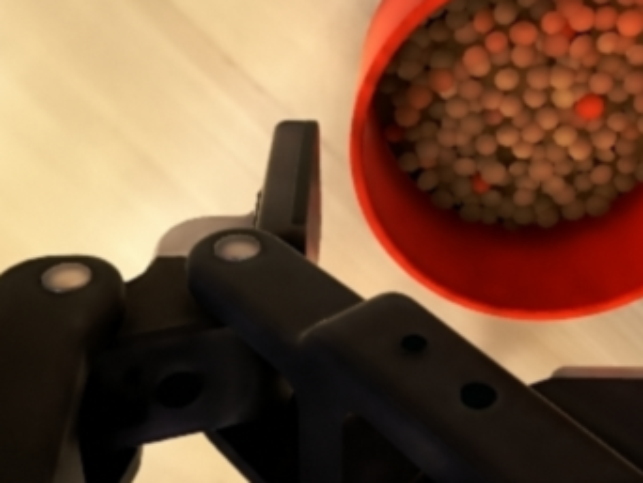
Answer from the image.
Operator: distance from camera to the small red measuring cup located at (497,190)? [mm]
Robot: 207 millimeters
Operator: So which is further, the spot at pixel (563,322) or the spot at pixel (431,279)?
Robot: the spot at pixel (563,322)
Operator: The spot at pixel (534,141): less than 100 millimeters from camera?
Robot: no
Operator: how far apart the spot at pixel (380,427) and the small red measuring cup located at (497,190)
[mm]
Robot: 124 millimeters
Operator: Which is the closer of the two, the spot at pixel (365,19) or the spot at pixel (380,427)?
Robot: the spot at pixel (380,427)
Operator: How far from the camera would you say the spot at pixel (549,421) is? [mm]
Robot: 85 millimeters
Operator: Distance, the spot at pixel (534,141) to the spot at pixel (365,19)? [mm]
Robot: 43 millimeters
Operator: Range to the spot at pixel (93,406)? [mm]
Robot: 114 millimeters
